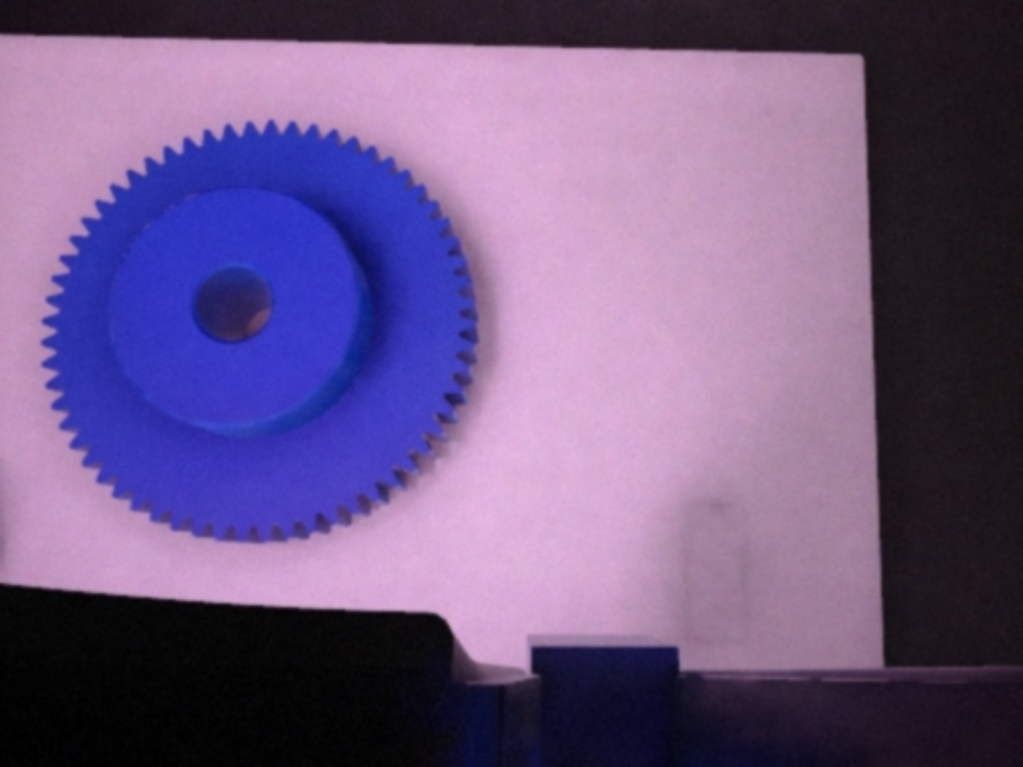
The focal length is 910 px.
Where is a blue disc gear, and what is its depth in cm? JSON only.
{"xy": [356, 234], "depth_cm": 13.2}
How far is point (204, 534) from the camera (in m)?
0.126
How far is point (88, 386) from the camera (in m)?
0.129
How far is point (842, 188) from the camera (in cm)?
14.2
